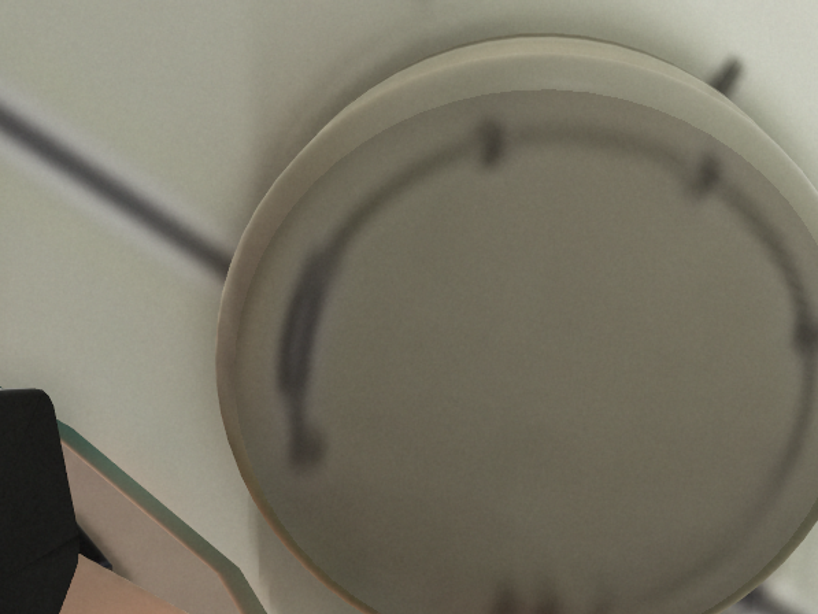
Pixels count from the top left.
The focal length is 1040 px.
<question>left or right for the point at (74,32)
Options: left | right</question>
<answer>left</answer>
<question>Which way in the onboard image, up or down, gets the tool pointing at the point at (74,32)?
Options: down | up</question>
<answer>up</answer>
